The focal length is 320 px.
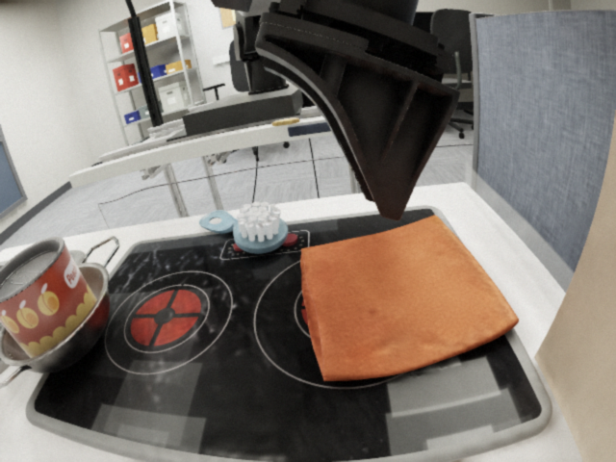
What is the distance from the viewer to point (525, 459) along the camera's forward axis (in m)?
0.081

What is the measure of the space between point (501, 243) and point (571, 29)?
0.191 m

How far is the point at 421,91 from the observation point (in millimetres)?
149

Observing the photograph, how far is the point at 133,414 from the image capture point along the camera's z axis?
0.398 ft

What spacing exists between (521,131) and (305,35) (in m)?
0.282

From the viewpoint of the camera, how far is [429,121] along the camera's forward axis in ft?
0.512

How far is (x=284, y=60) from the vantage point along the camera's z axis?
0.418 feet

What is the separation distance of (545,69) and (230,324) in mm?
333

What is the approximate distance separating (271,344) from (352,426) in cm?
6.1

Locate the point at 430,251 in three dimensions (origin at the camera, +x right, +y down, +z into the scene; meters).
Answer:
(0.074, 0.012, 0.183)

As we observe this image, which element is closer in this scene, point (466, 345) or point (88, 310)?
point (466, 345)

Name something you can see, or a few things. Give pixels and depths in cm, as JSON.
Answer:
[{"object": "orange folded cloth", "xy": [362, 290], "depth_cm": 16.9}, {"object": "blue brush", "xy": [265, 235], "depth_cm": 23.0}, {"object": "silver metal wok", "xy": [59, 359], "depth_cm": 12.5}]

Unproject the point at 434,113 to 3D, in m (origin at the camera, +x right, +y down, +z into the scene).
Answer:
(0.067, -0.062, 0.152)

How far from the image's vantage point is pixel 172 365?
0.485 ft

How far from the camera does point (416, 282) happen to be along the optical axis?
0.543 ft

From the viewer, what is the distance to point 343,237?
23.0cm

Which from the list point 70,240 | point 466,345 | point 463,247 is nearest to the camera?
point 466,345

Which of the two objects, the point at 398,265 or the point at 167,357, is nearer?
the point at 167,357
